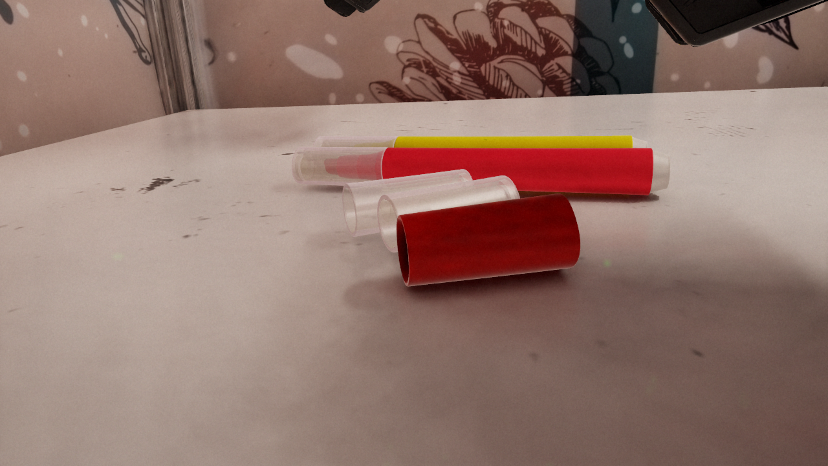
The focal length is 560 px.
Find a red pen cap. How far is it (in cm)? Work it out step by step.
Location: (455, 233)
Edge pixels: (397, 251), (578, 229)
Span in pixels = √((578 - 397)² + (251 - 229)²) = 182 px
True span ≈ 4.0 cm
Depth = focal length × true span / span in pixels = 560 × 4.0 / 182 = 12.3 cm
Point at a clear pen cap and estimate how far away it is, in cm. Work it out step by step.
Location: (357, 161)
Edge pixels: (339, 147), (339, 185)
Span in pixels = 185 - 147 = 38 px
True span ≈ 1.5 cm
Depth = focal length × true span / span in pixels = 560 × 1.5 / 38 = 22.1 cm
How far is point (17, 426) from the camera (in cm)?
8.3
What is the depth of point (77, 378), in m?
0.095
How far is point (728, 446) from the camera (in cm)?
7.3
